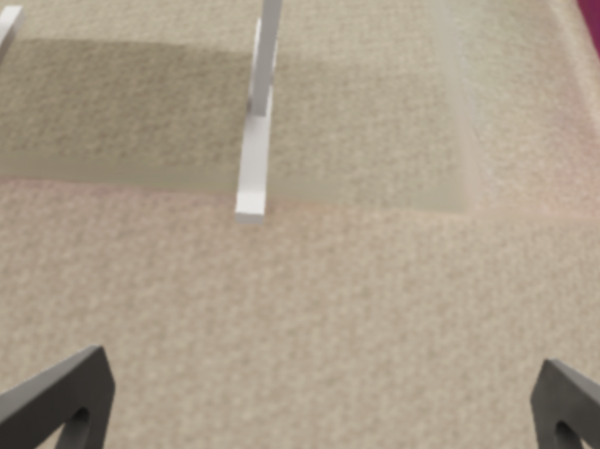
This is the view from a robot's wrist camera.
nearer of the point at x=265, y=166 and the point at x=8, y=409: the point at x=8, y=409
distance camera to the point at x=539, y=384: 10.3 centimetres
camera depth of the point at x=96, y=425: 10.1 centimetres
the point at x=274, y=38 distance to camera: 80.2 centimetres
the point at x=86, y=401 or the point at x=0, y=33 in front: the point at x=86, y=401
